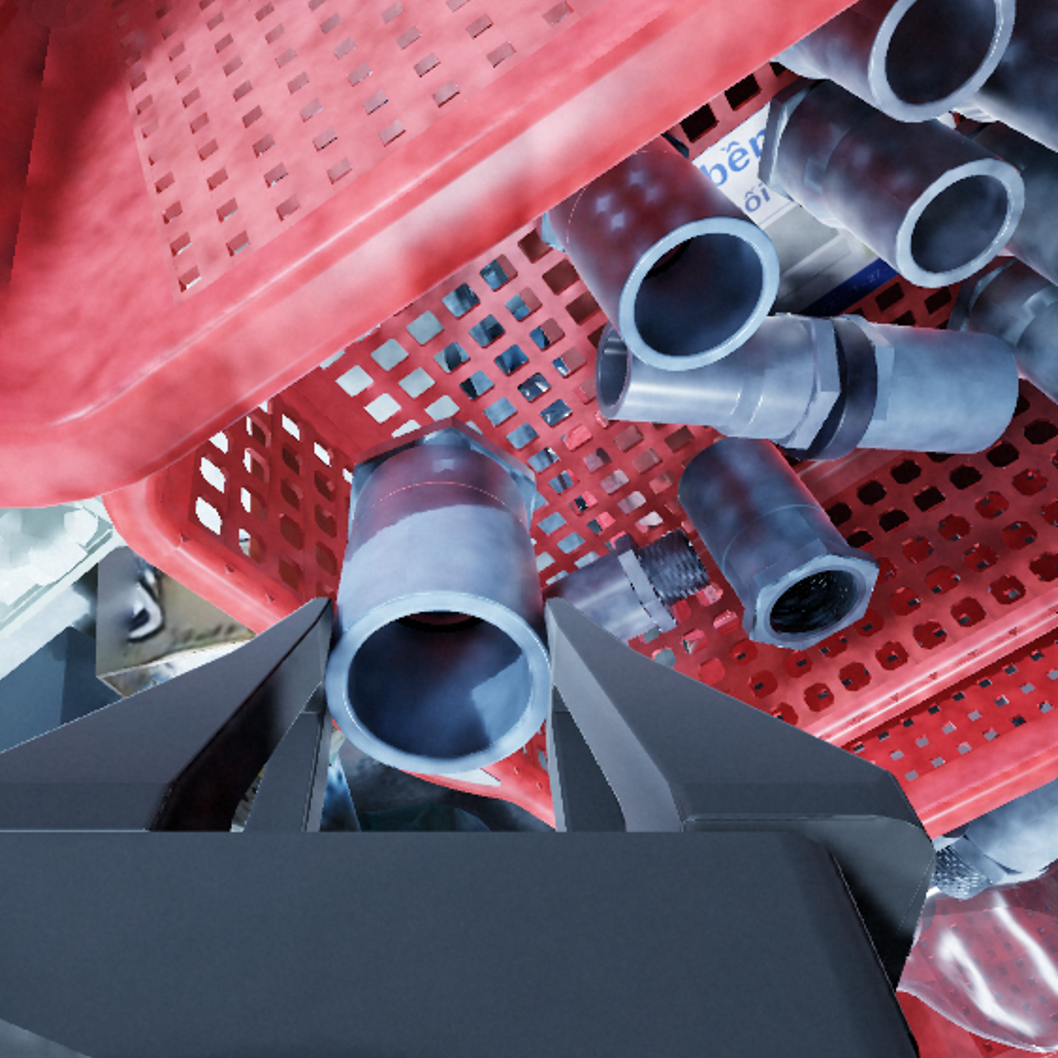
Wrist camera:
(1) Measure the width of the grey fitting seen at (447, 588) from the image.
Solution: 31 millimeters
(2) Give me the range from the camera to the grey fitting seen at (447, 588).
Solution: 136 millimeters
